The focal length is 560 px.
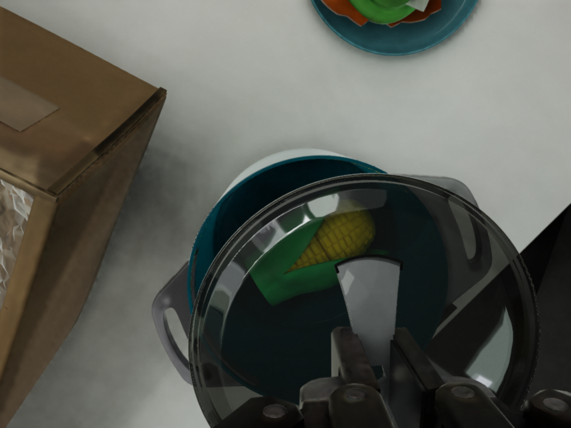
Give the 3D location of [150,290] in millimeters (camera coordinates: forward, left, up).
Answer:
(322, 78, -44)

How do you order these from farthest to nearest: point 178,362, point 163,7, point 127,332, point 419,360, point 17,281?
1. point 127,332
2. point 163,7
3. point 178,362
4. point 17,281
5. point 419,360

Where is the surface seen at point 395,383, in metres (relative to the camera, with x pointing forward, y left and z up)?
(0.154, -0.030, -0.047)

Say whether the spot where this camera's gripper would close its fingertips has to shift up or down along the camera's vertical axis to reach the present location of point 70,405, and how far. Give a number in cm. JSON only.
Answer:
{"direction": "down", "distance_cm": 7.1}

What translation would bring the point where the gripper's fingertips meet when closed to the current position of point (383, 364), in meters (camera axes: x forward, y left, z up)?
(-0.009, -0.003, 0.001)

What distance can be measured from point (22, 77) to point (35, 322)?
8.9 cm

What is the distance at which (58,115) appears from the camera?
0.193 metres

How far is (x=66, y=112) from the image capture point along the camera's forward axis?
7.77 inches

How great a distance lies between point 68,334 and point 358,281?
0.226 meters

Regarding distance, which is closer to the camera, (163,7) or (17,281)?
(17,281)

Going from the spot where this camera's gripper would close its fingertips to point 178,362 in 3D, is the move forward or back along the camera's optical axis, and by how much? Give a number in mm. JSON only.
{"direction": "forward", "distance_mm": 74}

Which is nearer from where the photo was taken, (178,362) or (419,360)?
(419,360)

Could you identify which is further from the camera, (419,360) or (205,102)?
(205,102)

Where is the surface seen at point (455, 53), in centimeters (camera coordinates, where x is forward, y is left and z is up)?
(30.4, -9.2, 8.7)

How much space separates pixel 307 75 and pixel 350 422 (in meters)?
0.224

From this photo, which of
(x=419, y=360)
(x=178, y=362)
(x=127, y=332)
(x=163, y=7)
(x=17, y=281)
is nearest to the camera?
(x=419, y=360)

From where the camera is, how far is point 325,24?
29.8cm

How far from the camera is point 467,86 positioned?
0.307 metres

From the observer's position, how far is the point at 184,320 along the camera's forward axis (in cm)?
24.2

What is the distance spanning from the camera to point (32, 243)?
165mm

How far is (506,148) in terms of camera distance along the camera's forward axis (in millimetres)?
315

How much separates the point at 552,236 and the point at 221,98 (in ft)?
3.029

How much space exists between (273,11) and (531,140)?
0.526 ft

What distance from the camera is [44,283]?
0.188 meters

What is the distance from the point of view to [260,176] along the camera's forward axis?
31.0 centimetres

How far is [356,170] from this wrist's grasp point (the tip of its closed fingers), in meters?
0.159

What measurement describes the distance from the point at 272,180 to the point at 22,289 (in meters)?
0.161
